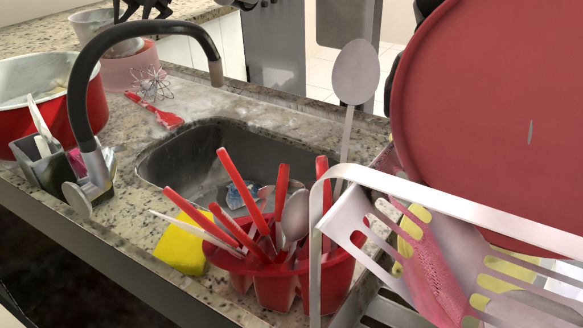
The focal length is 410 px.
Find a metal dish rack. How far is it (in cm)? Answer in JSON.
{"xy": [442, 259], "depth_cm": 36.2}
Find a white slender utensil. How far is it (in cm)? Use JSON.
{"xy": [209, 236], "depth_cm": 45.4}
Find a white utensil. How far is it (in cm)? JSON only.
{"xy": [39, 124], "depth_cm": 60.6}
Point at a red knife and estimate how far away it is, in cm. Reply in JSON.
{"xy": [258, 217], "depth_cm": 51.8}
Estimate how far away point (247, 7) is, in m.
1.176
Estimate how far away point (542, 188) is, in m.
0.350
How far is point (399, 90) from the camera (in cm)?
39.1
